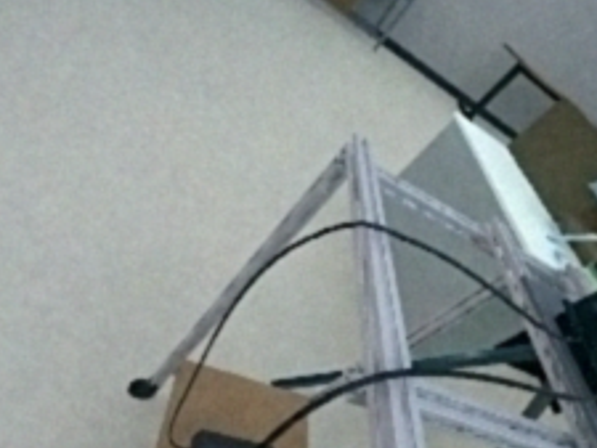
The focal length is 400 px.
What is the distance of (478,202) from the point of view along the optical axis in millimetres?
1225

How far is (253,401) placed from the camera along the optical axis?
2.487 feet

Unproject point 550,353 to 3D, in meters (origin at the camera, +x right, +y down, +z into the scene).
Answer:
(0.231, 0.122, 0.358)

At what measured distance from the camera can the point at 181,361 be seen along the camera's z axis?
2.321 ft

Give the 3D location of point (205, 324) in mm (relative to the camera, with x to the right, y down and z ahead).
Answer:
(-141, 162, 625)

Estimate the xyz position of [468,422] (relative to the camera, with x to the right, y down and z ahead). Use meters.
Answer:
(0.111, 0.132, 0.257)

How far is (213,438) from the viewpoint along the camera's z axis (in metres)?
0.644

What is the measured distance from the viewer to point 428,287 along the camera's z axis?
1.265 metres

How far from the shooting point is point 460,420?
255 mm

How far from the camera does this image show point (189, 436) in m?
0.663

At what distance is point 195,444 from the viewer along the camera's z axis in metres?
0.632

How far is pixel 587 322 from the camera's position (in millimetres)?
336
